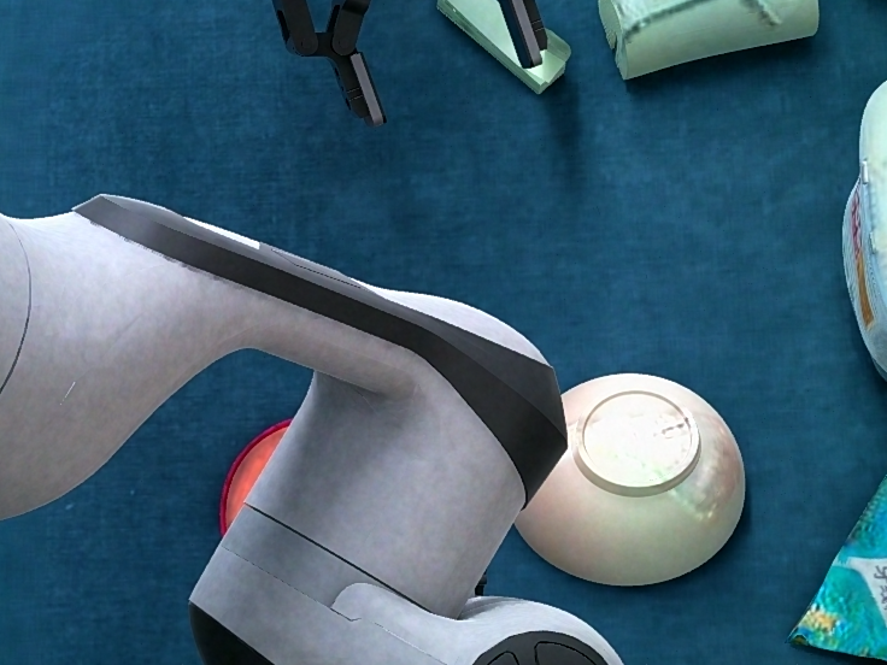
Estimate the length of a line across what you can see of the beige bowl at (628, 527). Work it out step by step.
Actual span ~ 10.6 cm
Edges: (602, 584), (677, 384)
Span in pixels = sqrt((677 - 602)**2 + (584 - 384)**2) = 214 px
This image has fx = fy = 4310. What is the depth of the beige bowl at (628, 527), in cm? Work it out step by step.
Depth = focal length * actual span / span in pixels = 4310 * 10.6 / 214 = 213.5 cm
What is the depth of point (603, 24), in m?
2.28
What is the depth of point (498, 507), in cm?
168.0
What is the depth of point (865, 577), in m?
2.12
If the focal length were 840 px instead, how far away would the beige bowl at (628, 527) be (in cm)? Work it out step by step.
Depth = focal length * actual span / span in pixels = 840 * 10.6 / 214 = 41.6 cm
